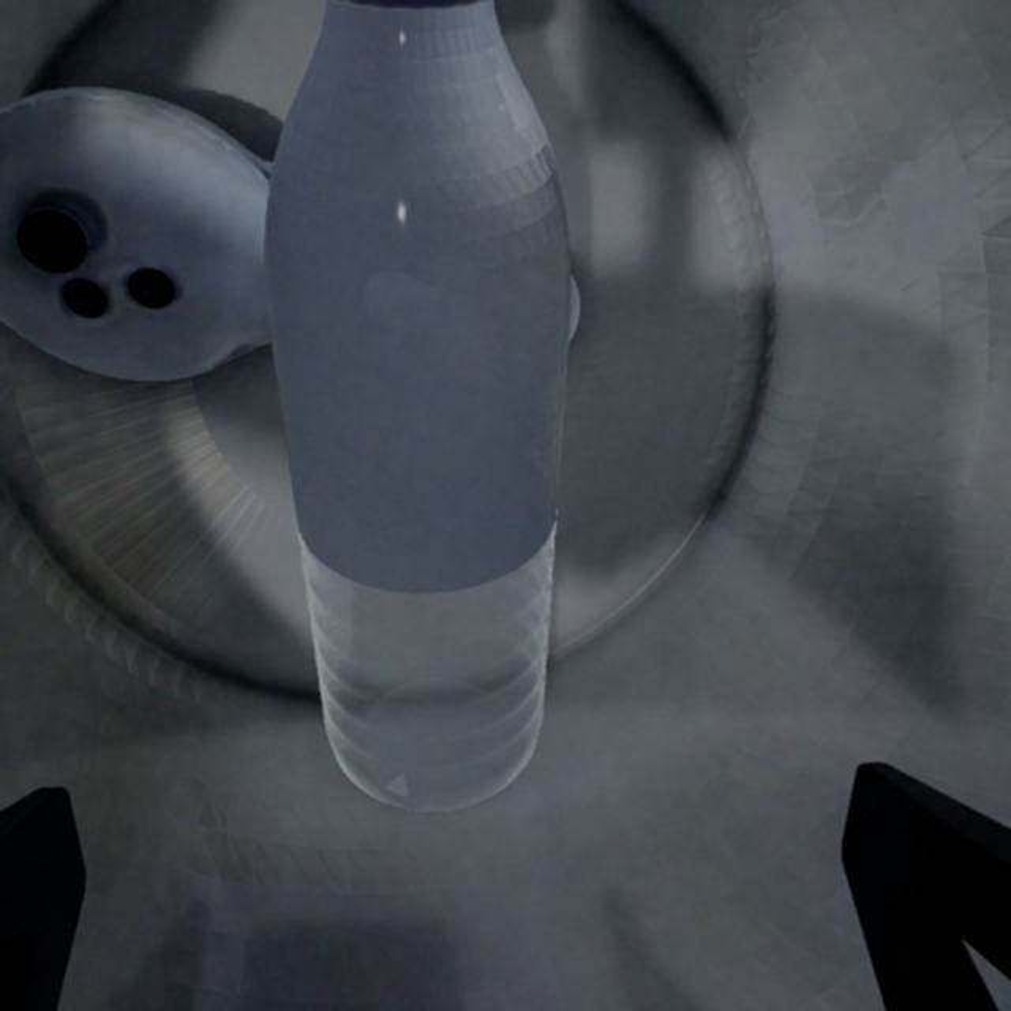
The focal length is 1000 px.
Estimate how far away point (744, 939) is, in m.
0.207
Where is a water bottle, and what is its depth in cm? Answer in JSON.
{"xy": [417, 242], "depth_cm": 16.5}
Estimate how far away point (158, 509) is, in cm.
27.9
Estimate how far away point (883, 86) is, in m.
0.194
